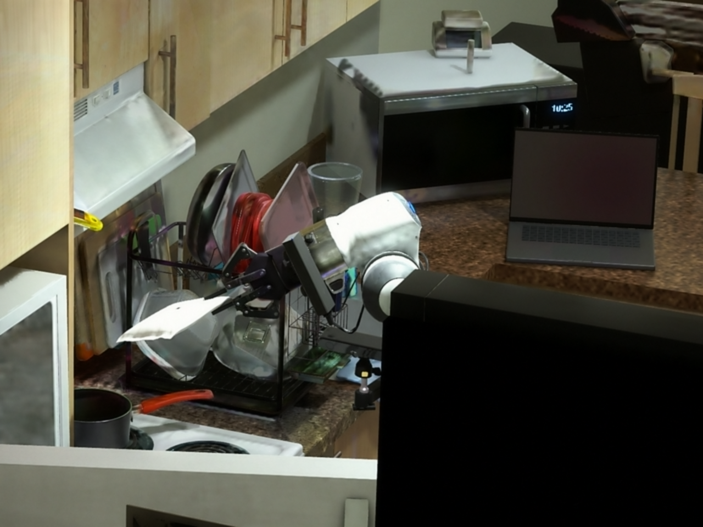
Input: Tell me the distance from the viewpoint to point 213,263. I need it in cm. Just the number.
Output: 596
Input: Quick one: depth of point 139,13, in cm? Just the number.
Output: 547
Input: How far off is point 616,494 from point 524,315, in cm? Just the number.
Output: 23
